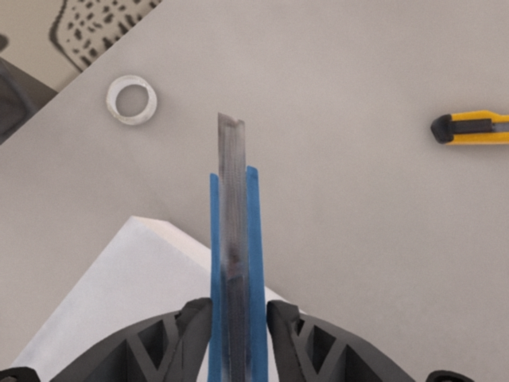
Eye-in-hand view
EE-frame delta to the clear tape roll at (x=145, y=114) - Left: 8.9 centimeters, up: 9.9 centimeters, forward: 20.0 centimeters.
end effector move to the yellow box cutter at (x=477, y=126) (L/R, U/D, F/B) - Right: 21.6 centimeters, up: 8.6 centimeters, forward: 17.6 centimeters.
